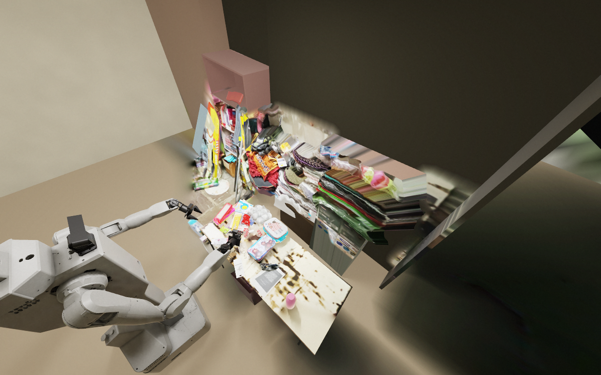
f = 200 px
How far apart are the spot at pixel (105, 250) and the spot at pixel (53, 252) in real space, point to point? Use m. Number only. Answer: 0.18
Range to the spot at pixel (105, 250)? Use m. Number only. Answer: 0.93
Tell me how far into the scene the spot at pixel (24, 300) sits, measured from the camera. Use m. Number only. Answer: 0.73
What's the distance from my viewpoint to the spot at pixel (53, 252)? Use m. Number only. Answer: 0.87
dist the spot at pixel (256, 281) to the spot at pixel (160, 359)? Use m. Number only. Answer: 0.97
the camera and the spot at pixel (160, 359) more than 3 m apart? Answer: Nope.
